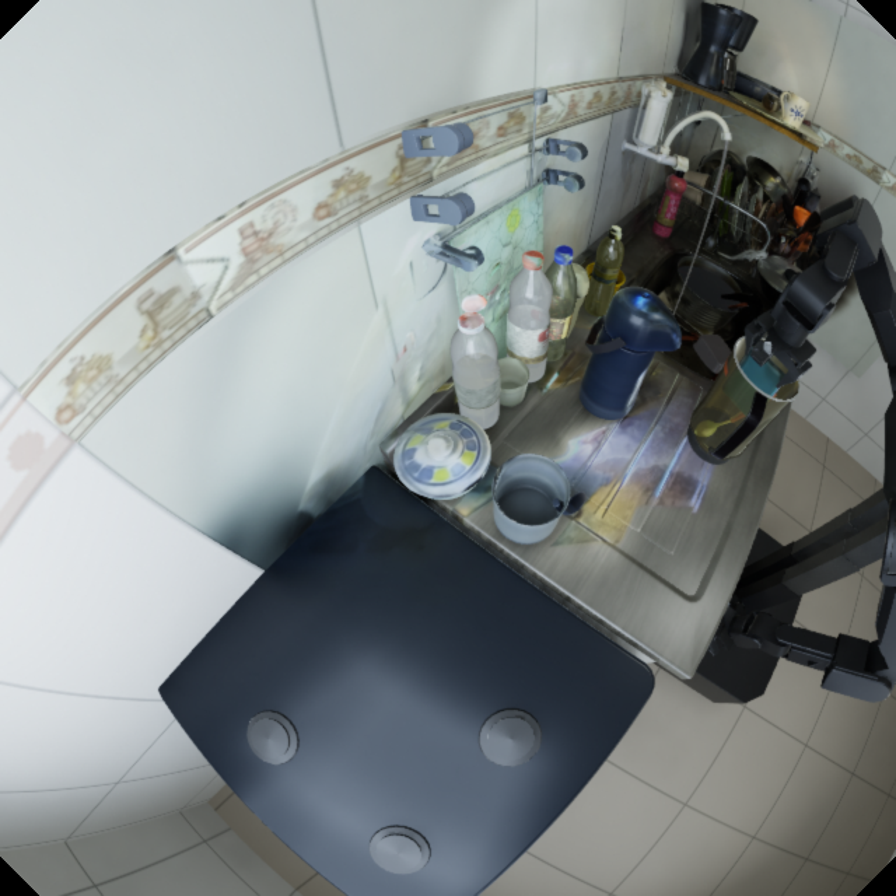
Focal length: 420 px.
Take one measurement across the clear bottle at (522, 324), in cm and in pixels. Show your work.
Physical span ≈ 7.8 cm
Opposite edges: (506, 323), (550, 326)
Span in the image = √((550 - 506)² + (326 - 323)²) = 44 px
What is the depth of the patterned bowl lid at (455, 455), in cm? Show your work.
Physical span ≈ 16.0 cm
Opposite edges: (393, 455), (491, 455)
Span in the image = 491 - 393 = 98 px
Distance from the camera = focal length × physical span / span in the image = 420 × 16.0 / 98 = 68.6 cm
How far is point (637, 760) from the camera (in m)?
1.095
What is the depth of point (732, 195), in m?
1.196
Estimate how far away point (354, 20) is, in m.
0.221
